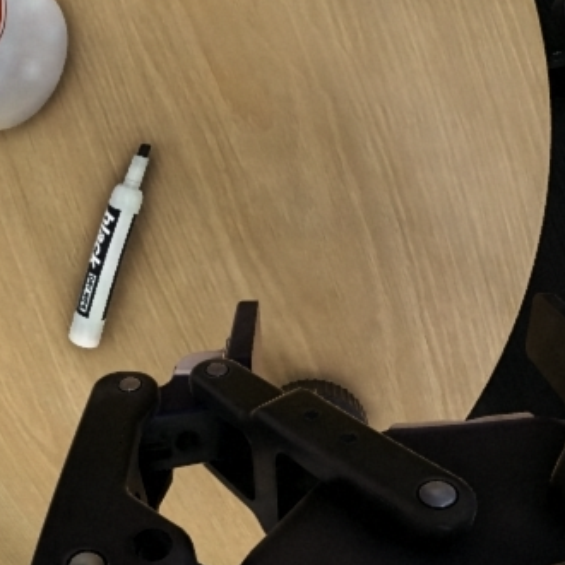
| viewer distance to the surface at (351, 297) (cm) | 28 |
| the surface at (432, 55) distance to camera (cm) | 25 |
| far object the surface at (173, 548) vs the marker at (105, 276) | marker at (105, 276) |
| estimated depth of the surface at (526, 146) (cm) | 26 |
